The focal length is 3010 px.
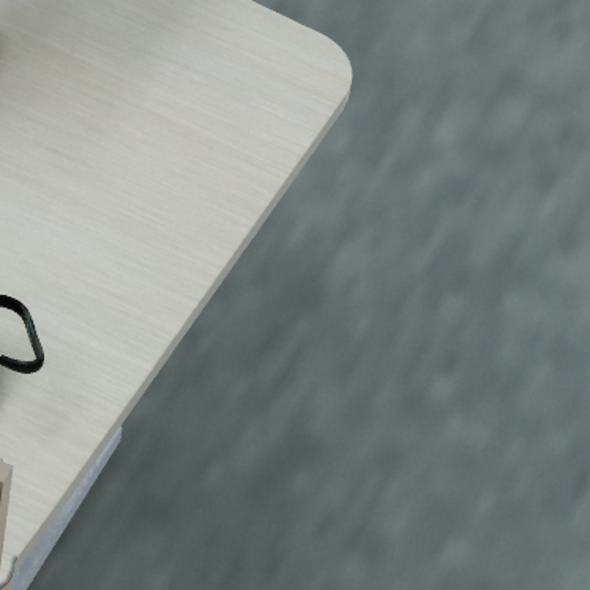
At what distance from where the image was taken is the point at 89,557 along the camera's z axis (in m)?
3.33

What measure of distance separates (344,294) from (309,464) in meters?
0.25

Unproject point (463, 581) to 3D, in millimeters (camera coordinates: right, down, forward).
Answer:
(188, 320, 3371)

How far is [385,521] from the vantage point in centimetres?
340.6

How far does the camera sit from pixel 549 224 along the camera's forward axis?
369.4cm

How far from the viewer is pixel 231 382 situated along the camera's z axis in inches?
137.52

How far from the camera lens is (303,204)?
3664 millimetres

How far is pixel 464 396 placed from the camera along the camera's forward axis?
3523 millimetres

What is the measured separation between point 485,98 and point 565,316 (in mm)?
345

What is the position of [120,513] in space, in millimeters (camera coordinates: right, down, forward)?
(-195, 244, 3368)

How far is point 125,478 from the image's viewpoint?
3396 mm

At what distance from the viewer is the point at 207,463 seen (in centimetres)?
342.3

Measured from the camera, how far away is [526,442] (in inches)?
137.60

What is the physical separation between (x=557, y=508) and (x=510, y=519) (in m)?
0.06

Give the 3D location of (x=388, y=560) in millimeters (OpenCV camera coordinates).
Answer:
(105, 298, 3375)

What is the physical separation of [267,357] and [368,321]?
0.446 feet
